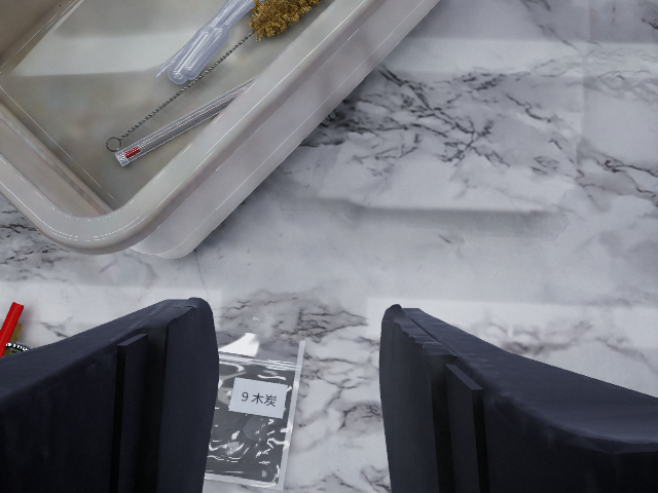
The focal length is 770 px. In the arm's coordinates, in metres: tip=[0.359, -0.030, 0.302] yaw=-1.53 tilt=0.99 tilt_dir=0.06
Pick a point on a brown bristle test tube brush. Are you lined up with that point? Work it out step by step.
Brown bristle test tube brush: pixel (267, 15)
Where the gripper would land if lowered straight down: (336, 383)
Error right in the picture: about -0.041 m
Error up in the picture: about 0.215 m
Picture right, in the arm's axes = (cos(yaw), sin(yaw)) = (cos(-1.53), sin(-1.53)) = (0.041, -0.999)
Picture up, in the arm's axes = (-sin(yaw), cos(yaw)) = (0.999, 0.041)
Move = error right * picture right + error up * picture up = -0.041 * (0.041, -0.999) + 0.215 * (0.999, 0.041) = (0.213, 0.050) m
New position = tip + move = (0.359, -0.030) + (0.213, 0.050) = (0.572, 0.020) m
Length of the move = sqrt(0.213^2 + 0.050^2) = 0.219 m
Lined up (within 0.02 m)? 0.219 >= 0.02, so no
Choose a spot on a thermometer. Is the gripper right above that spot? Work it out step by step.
Thermometer: pixel (203, 112)
Where the gripper would land if lowered straight down: (336, 383)
Error right in the picture: about -0.079 m
Error up in the picture: about 0.155 m
Picture right, in the arm's axes = (cos(yaw), sin(yaw)) = (cos(-1.53), sin(-1.53)) = (0.041, -0.999)
Picture up, in the arm's axes = (-sin(yaw), cos(yaw)) = (0.999, 0.041)
Move = error right * picture right + error up * picture up = -0.079 * (0.041, -0.999) + 0.155 * (0.999, 0.041) = (0.152, 0.085) m
New position = tip + move = (0.359, -0.030) + (0.152, 0.085) = (0.511, 0.055) m
Length of the move = sqrt(0.152^2 + 0.085^2) = 0.174 m
Lined up (within 0.02 m)? 0.174 >= 0.02, so no
